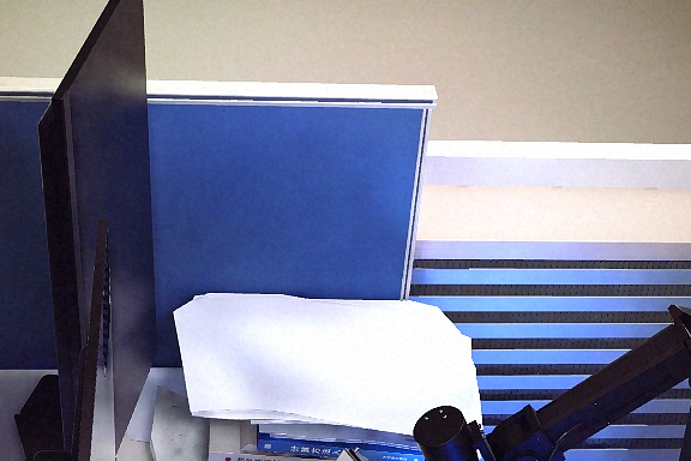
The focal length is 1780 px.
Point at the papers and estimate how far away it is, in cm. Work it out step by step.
Location: (362, 354)
Edge pixels: (181, 358), (476, 370)
Span in pixels = sqrt((476 - 181)^2 + (370 - 358)^2) = 295 px
Real span ≈ 39.8 cm
Distance from the camera = focal length * real span / span in pixels = 1780 * 39.8 / 295 = 240.1 cm
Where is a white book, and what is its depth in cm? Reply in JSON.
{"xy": [222, 449], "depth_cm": 233.7}
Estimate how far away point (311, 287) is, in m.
2.498
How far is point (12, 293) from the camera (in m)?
2.451
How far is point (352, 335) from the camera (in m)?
2.441
